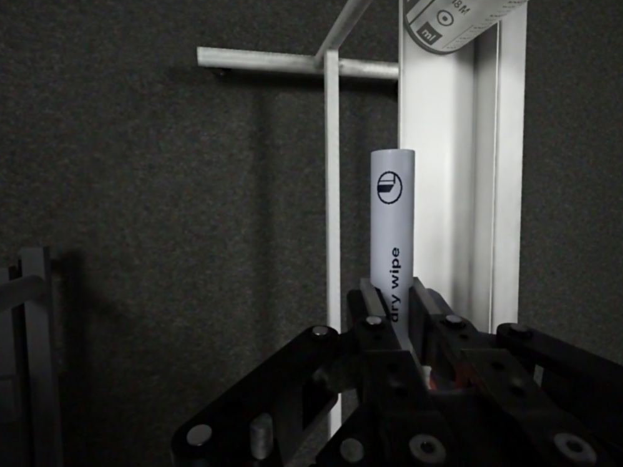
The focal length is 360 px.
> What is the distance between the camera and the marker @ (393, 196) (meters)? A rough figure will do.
0.15
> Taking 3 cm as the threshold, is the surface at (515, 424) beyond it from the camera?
yes
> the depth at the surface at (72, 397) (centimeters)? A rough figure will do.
84
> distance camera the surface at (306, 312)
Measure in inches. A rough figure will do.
38
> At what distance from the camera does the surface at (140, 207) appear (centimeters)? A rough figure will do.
85
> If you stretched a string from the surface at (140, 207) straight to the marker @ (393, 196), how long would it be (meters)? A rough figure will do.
0.83
